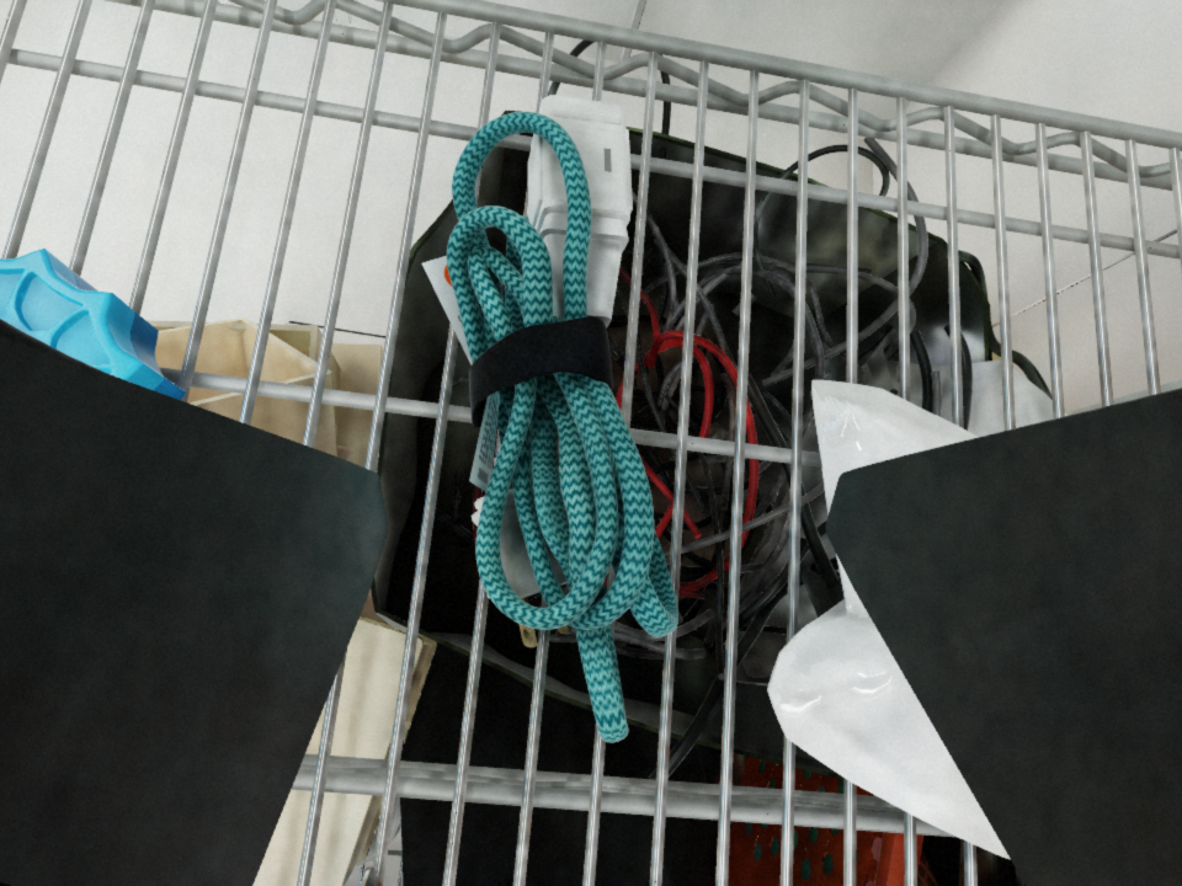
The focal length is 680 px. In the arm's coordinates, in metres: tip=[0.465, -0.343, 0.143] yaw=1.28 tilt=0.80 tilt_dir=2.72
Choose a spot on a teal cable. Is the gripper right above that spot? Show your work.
Teal cable: pixel (511, 361)
Where the gripper would land: (550, 534)
Offset right in the image ≈ -0.012 m
Offset up in the image ≈ 0.043 m
Image right, in the arm's axes = (cos(yaw), sin(yaw)) = (cos(1.28), sin(1.28)) = (0.287, 0.958)
Image up, in the arm's axes = (-sin(yaw), cos(yaw)) = (-0.958, 0.287)
Move = offset right * image right + offset up * image up = -0.012 * (0.287, 0.958) + 0.043 * (-0.958, 0.287) = (-0.045, 0.001) m
Goal = tip + move = (0.465, -0.343) + (-0.045, 0.001) = (0.420, -0.342) m
Length of the move = sqrt((-0.045)^2 + 0.001^2) = 0.045 m
Lined up (within 0.02 m)? 0.045 >= 0.02, so no
